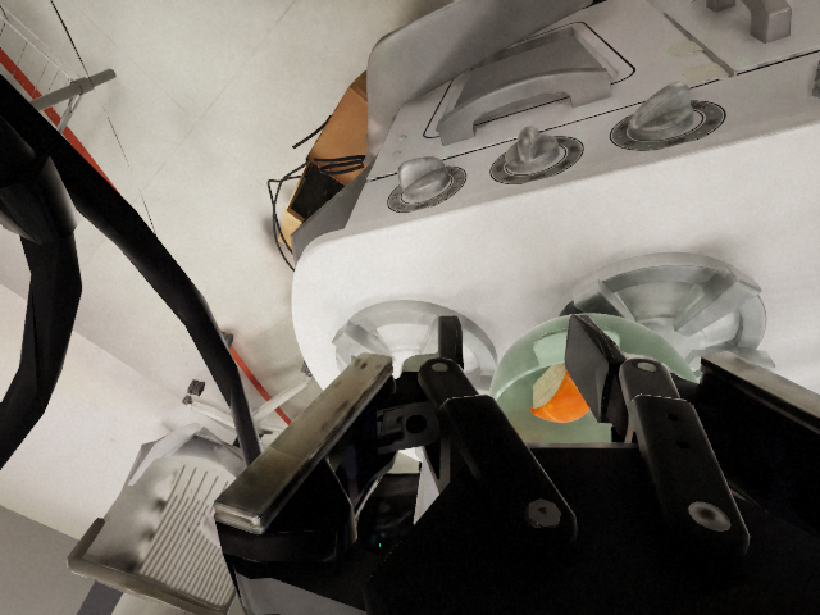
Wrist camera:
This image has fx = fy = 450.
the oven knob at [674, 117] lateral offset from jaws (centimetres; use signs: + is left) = -10.5
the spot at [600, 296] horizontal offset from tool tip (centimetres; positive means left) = -7.0
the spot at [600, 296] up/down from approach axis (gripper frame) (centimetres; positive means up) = -2.0
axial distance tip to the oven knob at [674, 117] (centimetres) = 12.3
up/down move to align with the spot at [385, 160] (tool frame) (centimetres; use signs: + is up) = 4.5
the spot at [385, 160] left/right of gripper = left
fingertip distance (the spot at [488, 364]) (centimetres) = 17.8
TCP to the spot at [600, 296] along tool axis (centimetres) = 9.6
